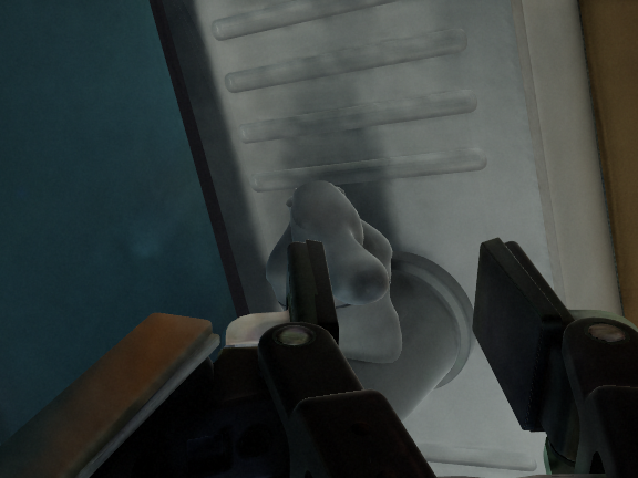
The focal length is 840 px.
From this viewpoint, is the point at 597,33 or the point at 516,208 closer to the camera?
the point at 516,208

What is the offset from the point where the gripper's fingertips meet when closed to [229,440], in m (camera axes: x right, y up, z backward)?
(-0.029, -0.021, 0.053)

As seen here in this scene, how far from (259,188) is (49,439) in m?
0.212

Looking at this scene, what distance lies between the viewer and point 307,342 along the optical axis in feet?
0.409

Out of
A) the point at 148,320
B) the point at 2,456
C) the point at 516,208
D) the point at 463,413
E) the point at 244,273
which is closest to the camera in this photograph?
the point at 2,456

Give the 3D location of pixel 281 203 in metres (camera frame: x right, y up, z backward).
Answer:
(-0.013, 0.013, -0.298)

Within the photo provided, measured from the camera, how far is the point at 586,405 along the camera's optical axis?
112 mm

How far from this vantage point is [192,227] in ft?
0.807

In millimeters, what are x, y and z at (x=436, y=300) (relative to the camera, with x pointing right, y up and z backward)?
(38, -20, -270)

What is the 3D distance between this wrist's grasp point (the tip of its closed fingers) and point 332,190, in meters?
0.063

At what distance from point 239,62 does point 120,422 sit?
7.96 inches

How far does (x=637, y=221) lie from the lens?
34.3cm

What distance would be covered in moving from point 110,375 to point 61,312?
0.308 ft

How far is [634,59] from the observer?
1.048 feet

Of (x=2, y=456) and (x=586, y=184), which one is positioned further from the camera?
(x=586, y=184)

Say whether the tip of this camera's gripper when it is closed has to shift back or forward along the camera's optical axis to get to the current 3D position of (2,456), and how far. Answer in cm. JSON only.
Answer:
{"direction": "back", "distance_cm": 8.2}

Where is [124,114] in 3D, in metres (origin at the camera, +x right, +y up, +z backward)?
(-0.052, 0.033, -0.222)

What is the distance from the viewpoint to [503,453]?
29.7cm

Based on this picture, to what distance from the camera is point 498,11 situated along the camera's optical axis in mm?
239

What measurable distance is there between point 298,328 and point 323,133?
0.524 feet

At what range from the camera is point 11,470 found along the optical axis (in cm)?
9.0

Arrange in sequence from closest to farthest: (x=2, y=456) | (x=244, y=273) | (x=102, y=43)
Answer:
(x=2, y=456)
(x=102, y=43)
(x=244, y=273)

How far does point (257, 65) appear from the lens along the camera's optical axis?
0.925ft

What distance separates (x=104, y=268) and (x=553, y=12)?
0.180m

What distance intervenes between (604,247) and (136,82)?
205mm

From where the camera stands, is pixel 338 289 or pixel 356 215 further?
pixel 356 215

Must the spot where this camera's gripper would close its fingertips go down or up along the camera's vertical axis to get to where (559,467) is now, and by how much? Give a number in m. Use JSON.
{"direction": "down", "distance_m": 0.028}
